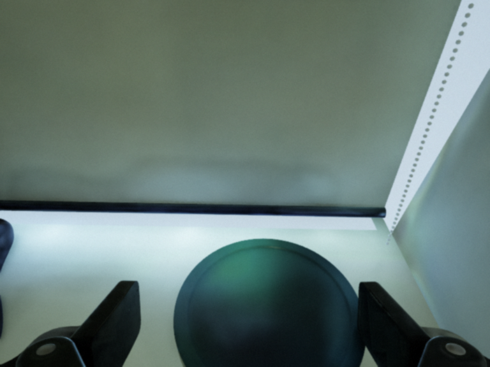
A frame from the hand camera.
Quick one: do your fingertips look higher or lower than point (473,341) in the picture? Higher
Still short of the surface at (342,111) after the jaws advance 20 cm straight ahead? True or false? True
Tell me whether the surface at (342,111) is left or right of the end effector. Right
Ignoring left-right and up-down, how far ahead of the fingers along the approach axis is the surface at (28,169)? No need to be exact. 29 cm
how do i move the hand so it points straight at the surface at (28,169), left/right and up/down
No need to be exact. 30 cm to the left, 3 cm up
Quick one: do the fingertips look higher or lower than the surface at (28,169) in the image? Lower
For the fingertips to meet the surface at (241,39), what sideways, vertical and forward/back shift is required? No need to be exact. 1 cm to the left, 17 cm up, 21 cm forward
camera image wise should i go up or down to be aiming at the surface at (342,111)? Up
